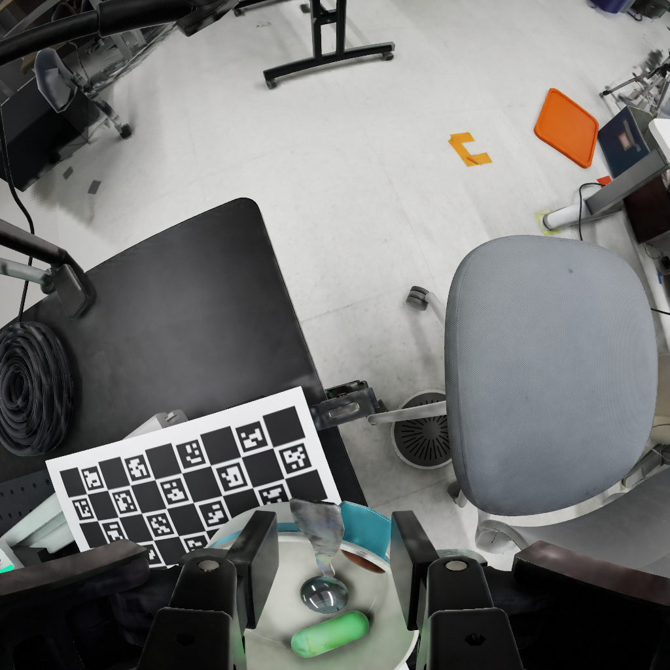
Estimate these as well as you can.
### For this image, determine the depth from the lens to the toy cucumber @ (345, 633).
I'd estimate 15.5 centimetres.

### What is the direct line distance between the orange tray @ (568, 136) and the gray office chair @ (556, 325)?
Around 129.4 centimetres, point to point.

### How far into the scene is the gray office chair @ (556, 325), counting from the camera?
Maybe 47.9 centimetres.

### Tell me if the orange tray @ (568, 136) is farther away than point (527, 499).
yes

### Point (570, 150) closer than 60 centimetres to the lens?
no

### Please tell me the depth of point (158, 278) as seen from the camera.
Depth: 25.5 centimetres.

